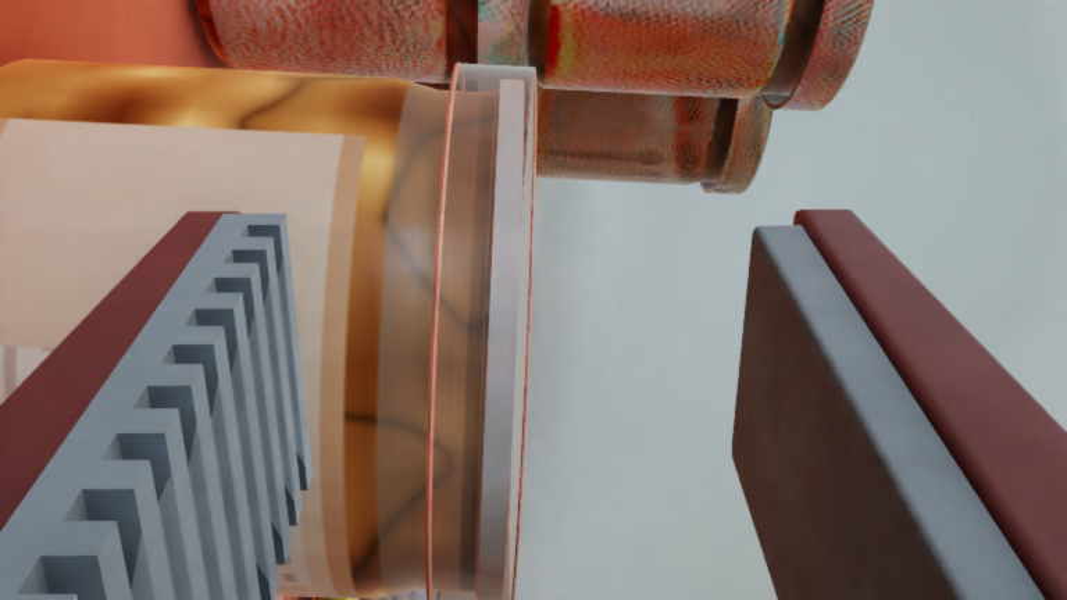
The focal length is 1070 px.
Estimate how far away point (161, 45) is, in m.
0.245
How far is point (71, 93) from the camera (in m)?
0.147
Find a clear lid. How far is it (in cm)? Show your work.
Location: (480, 547)
Edges: (430, 330), (530, 335)
Apparent size = sqrt((530 - 430)**2 + (335 - 330)**2) = 100 px
Actual size ~ 1.2 cm
Depth = focal length * actual size / apparent size = 1070 * 1.2 / 100 = 12.8 cm
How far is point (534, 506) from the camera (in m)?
0.678
